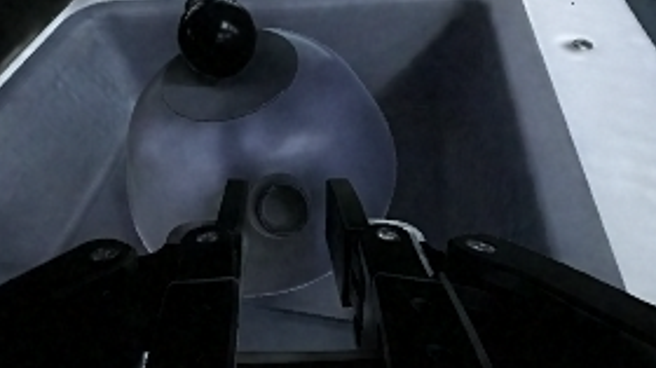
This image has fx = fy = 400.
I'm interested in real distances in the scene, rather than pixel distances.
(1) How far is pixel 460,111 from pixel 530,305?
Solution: 5.5 inches.
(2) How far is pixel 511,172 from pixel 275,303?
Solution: 4.4 inches.
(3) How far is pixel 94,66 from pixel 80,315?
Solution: 8.0 inches.
